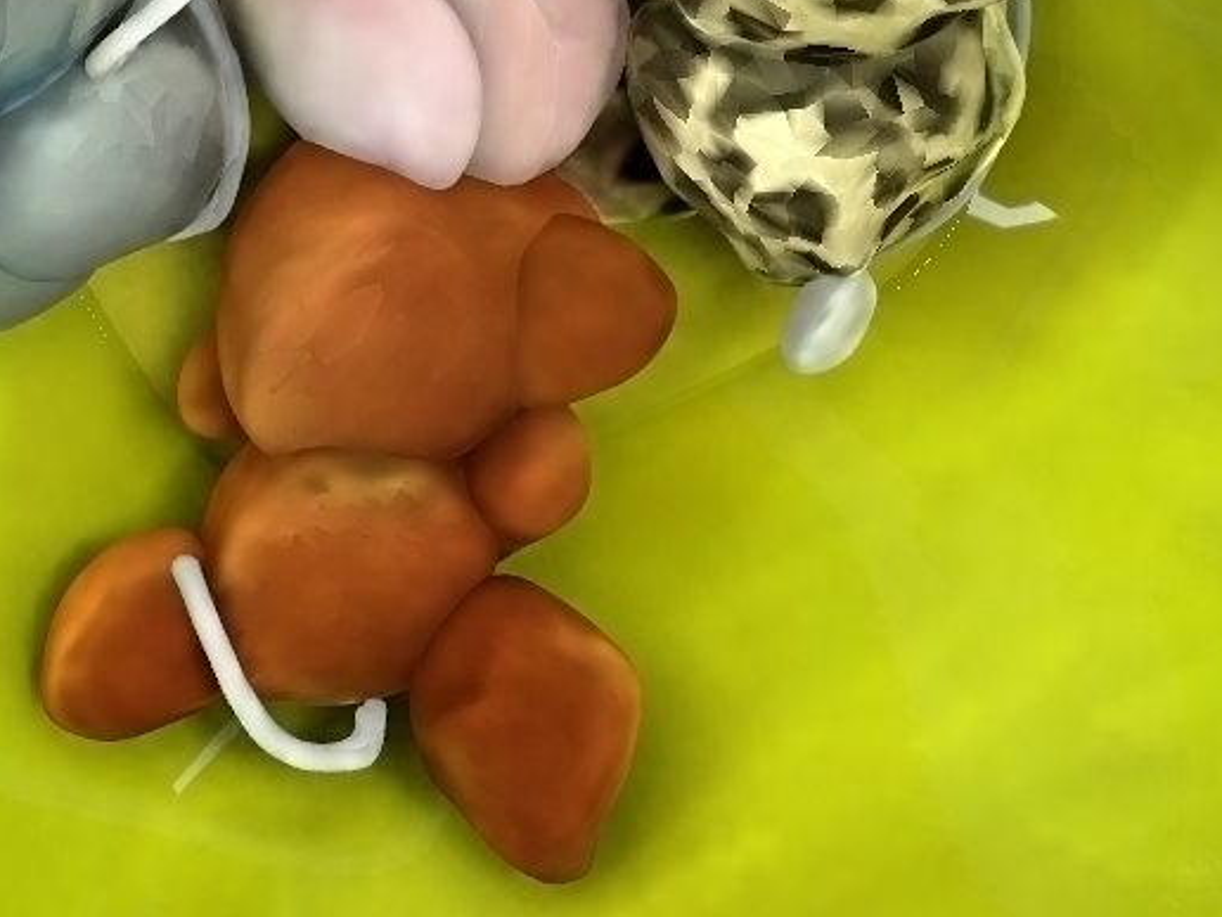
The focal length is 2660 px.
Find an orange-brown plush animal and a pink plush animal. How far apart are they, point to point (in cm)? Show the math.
Orange-brown plush animal: at (384, 467), depth ~ 28.0 cm
Pink plush animal: at (432, 60), depth ~ 25.6 cm
Difference across the image ~ 3.8 cm
Depth difference = 28.0 - 25.6 = 2.4 cm
Total distance = sqrt(difference across the image**2 + depth difference**2) = sqrt(3.8**2 + 2.4**2) = 4.5 cm
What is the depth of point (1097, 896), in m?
0.263
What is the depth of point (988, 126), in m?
0.267
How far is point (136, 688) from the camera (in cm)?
29.0
